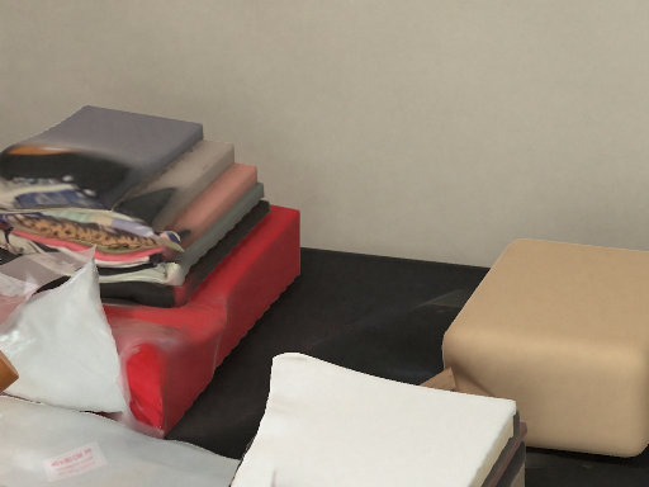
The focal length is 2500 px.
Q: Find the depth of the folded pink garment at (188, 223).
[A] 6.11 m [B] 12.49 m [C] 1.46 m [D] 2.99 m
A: D
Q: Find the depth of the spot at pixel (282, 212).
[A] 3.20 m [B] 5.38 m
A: A
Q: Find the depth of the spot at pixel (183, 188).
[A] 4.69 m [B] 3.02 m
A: B
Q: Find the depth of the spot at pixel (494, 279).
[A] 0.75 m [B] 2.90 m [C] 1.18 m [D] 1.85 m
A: B
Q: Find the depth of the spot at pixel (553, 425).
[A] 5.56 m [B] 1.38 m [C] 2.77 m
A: C
